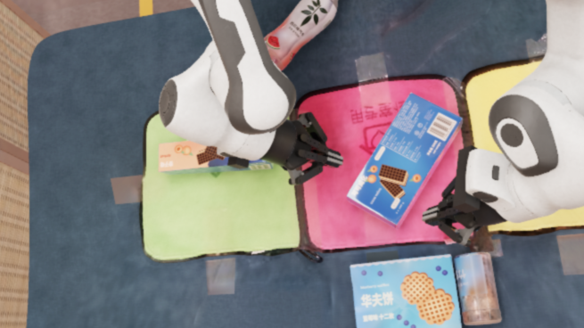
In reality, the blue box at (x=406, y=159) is 0.10 m wide.
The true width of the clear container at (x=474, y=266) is 0.06 m.
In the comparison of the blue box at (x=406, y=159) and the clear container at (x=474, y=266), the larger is the blue box.
